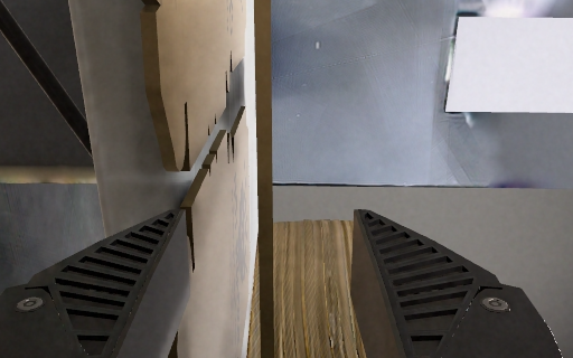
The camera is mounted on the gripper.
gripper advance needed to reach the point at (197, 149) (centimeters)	8.1
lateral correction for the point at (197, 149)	left
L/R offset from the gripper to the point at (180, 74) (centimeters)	left 3.3
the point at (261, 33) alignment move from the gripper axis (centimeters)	left 0.2, up 6.0
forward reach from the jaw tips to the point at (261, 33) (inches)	0.5
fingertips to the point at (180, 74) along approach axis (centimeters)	5.2
